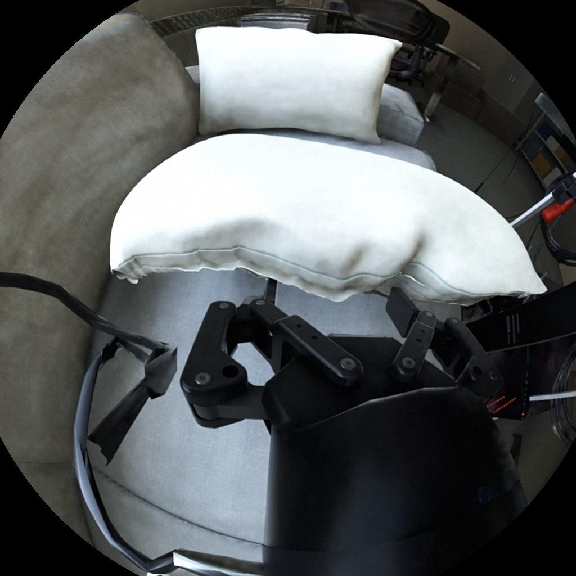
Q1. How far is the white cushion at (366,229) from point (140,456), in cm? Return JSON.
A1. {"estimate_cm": 40.1}

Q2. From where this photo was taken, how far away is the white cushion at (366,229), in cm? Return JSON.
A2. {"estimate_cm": 11.7}

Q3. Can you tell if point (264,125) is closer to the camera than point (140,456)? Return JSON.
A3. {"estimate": false}

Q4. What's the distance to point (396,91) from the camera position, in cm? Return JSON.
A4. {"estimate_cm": 42.6}

